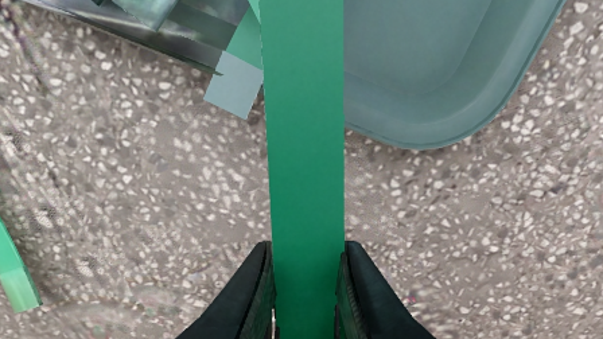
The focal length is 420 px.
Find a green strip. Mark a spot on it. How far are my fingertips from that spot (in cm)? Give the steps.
Where the fingertips would meet: pixel (305, 264), depth ≈ 10.2 cm
Green strip: pixel (300, 182), depth ≈ 8.7 cm
Forward = object depth - fingertip depth = 8.7 - 10.2 = -1.5 cm
Right of the fingertips ≈ -0.1 cm
Down from the fingertips ≈ -1.9 cm
Total distance = √(forward² + right² + down²) = √((-1.5)² + (-0.1)² + (-1.9)²) = 2.4 cm
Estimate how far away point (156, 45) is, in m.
0.146
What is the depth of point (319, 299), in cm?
9.5
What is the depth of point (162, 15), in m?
0.141
